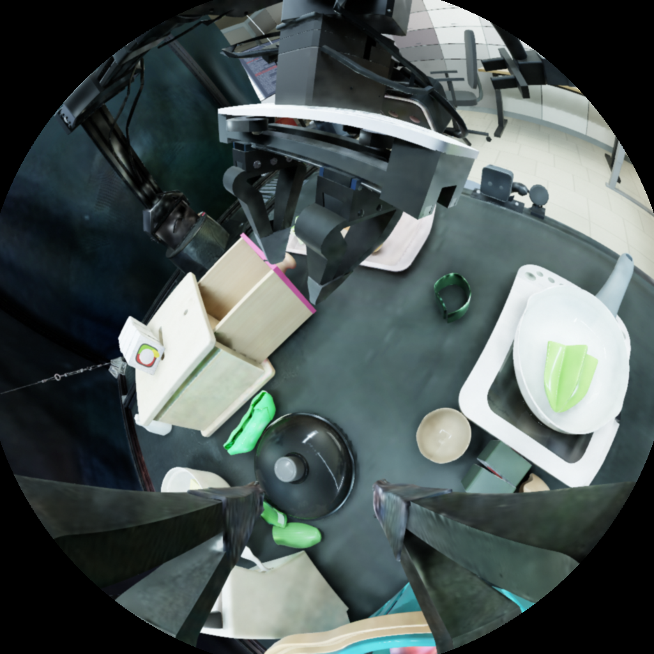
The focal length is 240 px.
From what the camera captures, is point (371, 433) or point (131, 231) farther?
point (131, 231)

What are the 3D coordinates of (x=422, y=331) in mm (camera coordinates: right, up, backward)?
(98, -5, -232)

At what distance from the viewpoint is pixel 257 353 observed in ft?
0.891

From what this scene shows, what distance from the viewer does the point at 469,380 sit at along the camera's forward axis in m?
0.163

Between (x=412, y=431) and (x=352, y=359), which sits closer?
(x=412, y=431)

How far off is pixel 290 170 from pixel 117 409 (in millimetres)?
640

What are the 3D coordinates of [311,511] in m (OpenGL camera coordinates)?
(-0.015, -0.179, -0.183)

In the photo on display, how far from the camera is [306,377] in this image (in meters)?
0.266

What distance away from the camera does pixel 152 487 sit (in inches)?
11.26

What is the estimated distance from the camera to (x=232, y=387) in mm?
262

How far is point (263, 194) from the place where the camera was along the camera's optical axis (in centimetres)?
55.6

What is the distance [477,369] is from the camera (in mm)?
164

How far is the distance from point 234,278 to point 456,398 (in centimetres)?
30.4

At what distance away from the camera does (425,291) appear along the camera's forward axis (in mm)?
250

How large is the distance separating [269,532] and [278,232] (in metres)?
0.304

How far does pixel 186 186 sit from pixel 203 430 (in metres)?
0.600

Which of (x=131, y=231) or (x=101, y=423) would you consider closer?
(x=101, y=423)
